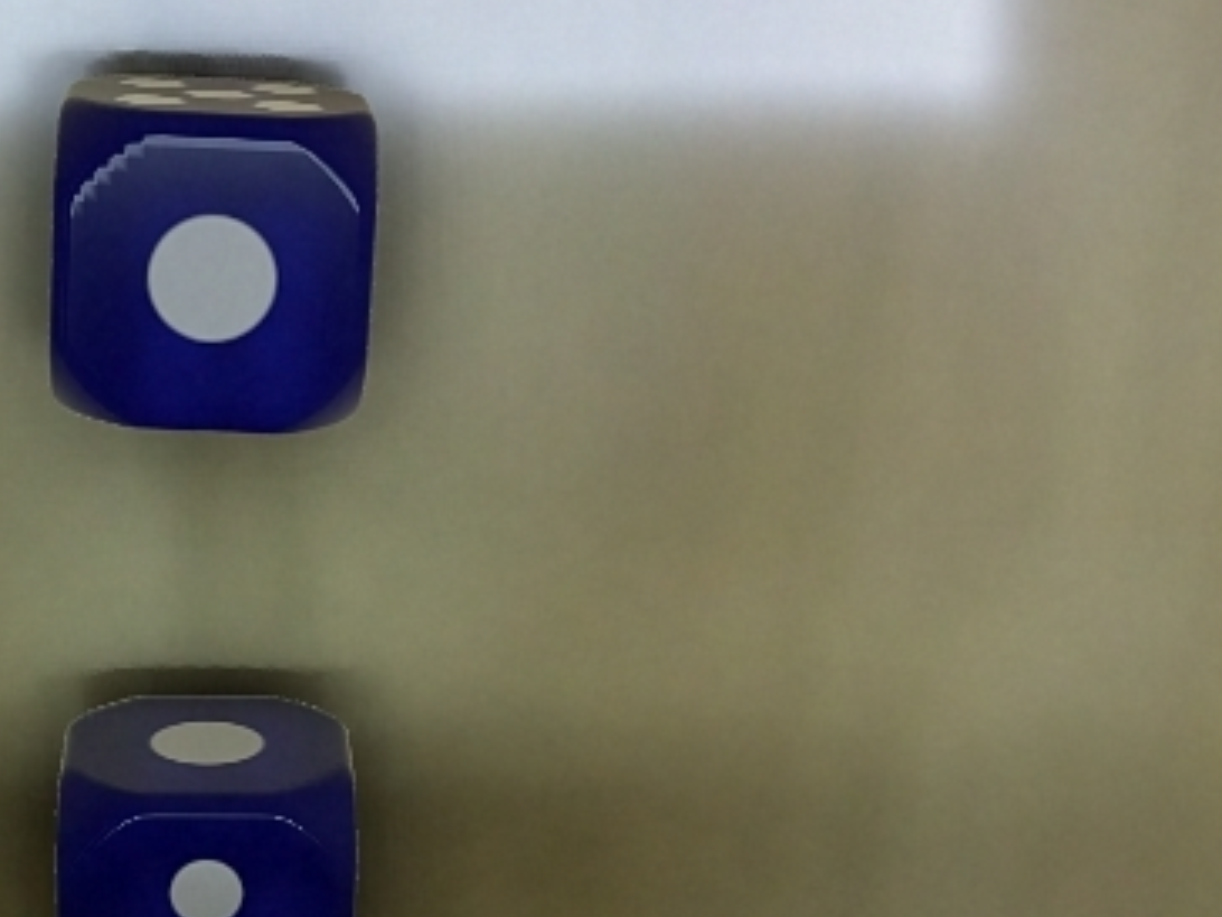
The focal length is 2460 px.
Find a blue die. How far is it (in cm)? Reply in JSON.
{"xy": [273, 287], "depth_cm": 9.2}
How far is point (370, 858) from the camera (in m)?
0.11
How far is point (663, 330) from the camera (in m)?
0.10
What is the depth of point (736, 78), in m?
0.10
